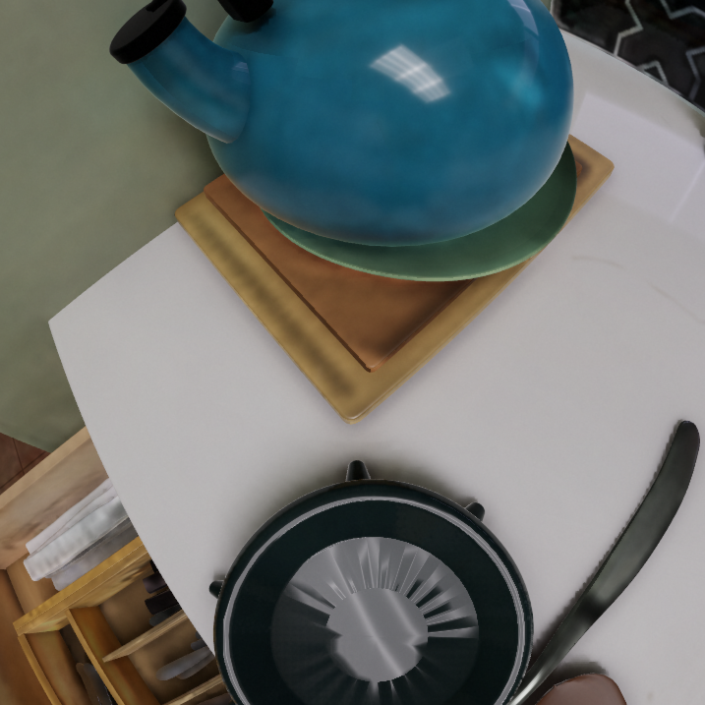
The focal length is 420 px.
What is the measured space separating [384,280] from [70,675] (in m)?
0.492

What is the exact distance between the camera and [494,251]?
0.693ft

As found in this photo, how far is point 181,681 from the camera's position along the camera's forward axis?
0.307 metres

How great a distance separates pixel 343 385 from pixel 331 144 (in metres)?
0.116

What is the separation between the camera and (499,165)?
0.466ft

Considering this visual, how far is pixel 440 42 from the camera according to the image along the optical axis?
4.51 inches

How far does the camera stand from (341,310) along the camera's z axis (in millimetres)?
221

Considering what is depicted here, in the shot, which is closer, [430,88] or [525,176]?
[430,88]

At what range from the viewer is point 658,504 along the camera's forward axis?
17.4 cm

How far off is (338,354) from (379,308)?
0.032 m

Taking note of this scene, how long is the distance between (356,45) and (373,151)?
3.9 cm

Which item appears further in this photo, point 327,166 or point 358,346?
point 358,346

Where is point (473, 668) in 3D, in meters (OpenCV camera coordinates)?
(0.053, 0.128, 0.136)

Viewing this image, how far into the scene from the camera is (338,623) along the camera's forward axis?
5.94 inches

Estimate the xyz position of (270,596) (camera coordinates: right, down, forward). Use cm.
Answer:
(-3.0, 9.9, 15.0)

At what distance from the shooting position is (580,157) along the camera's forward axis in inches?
10.48

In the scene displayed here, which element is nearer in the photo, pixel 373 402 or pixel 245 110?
pixel 245 110
